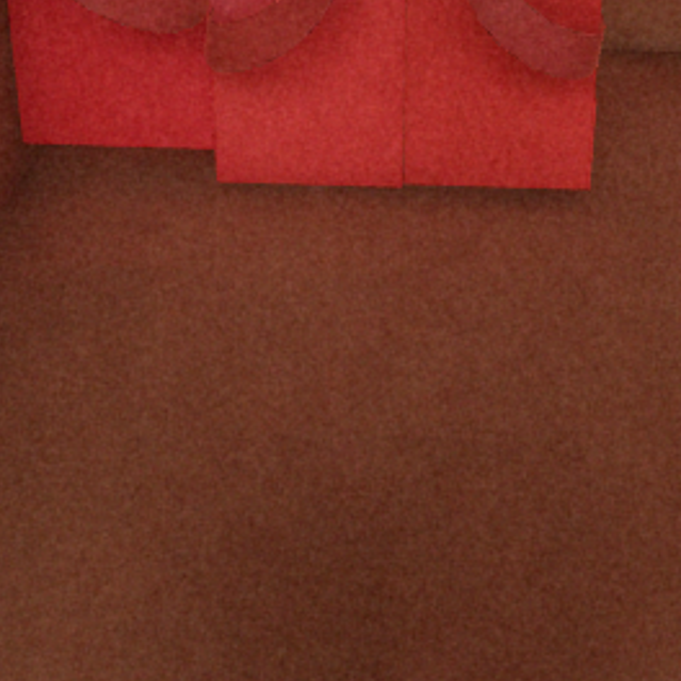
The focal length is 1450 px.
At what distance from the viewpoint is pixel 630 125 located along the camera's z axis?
0.50 meters

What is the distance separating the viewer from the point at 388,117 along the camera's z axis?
43.5cm

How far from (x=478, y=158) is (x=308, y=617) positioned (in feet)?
0.63

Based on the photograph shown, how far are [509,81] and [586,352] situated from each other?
0.325 feet

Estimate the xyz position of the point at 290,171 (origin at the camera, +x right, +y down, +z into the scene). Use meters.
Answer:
(-0.015, -0.052, 0.447)

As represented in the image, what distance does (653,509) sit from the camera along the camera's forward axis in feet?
1.03

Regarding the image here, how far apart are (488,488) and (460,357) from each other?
5.4 centimetres

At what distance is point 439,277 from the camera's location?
40.3 centimetres

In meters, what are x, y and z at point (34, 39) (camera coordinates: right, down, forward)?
(-0.088, -0.088, 0.431)

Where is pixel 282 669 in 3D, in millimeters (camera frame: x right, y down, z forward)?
(-10, 60, 277)

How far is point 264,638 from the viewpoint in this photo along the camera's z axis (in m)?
0.28

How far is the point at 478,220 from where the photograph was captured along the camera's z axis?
43.2 cm

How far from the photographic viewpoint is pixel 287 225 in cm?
42.9

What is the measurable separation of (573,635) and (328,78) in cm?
20.6

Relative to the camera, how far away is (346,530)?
310mm

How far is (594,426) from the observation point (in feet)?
1.12
